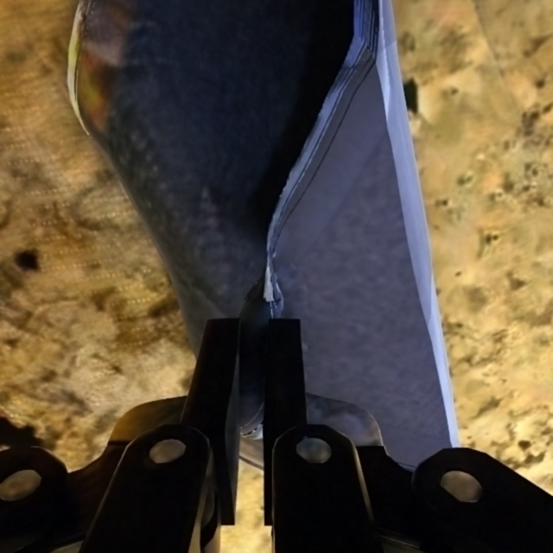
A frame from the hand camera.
Distance of point 289,254 from the lens in cm? Roughly is fine. Just the number. -> 11
I'm trying to figure out how much farther back point 40,416 is than point 231,167. Any idea in cm? Roughly is fine. Just the number. -> 3
Tell me how far into the scene point 433,439 sits, measured from the camera. (in cm) Roughly is fine. Just the number. -> 14
Tell me how far into the scene point 85,69 sits, measured from the camera. (in cm) Roughly is fine. Just the number. -> 13
Calculate the distance from point 40,416 to point 111,444. (in cm) Roughly is fine. Just the number. -> 12
In this photo, does point 175,284 lie less than 40 centimetres from the point the shot was taken from? (yes/no) -> yes
Judging from the image, how far is point 85,69 from point 289,254 in cm? Roughly is fine. Just the number. -> 7
What is the Euclidean distance between point 433,439 and point 231,167 in cm? Roughly is fine. Just the number. -> 10
